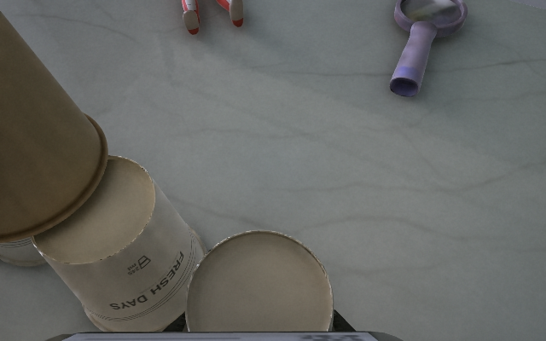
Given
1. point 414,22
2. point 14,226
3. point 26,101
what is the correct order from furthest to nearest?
point 414,22
point 14,226
point 26,101

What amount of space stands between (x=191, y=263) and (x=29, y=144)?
10.3 centimetres

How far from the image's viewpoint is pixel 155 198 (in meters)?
0.170

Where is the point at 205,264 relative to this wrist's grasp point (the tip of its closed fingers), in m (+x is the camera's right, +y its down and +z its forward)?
(-0.021, -0.024, -0.016)

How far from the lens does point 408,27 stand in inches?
13.82

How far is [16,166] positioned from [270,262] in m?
0.096

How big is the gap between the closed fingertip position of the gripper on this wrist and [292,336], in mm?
138

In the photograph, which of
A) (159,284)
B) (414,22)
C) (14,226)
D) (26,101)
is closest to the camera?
(26,101)

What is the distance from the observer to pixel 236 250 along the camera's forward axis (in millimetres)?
155

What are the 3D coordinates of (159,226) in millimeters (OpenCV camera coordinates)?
(-49, 24, 172)

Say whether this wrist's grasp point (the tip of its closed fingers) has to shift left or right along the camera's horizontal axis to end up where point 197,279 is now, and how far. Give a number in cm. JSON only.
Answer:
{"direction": "left", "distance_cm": 2.3}

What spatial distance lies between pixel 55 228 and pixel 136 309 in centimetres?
5.6

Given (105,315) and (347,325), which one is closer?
(347,325)

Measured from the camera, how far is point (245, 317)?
141 millimetres

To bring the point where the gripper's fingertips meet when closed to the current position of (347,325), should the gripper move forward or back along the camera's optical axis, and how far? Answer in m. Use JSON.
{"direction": "back", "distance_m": 0.021}

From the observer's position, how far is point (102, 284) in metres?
0.167

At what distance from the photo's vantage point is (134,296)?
7.18 inches

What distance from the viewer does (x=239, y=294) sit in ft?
0.476

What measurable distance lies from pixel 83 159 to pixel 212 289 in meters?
0.076

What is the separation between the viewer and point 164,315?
0.686ft

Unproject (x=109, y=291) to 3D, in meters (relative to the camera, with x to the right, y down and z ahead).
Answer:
(-0.071, 0.053, 0.173)

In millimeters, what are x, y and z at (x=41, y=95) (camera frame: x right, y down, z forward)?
(-82, -27, 140)

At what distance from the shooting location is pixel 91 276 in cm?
16.1

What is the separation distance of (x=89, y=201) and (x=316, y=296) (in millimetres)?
105

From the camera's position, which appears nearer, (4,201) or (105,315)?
(4,201)

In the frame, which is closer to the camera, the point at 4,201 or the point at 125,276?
the point at 4,201

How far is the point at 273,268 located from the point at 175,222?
6.4 centimetres
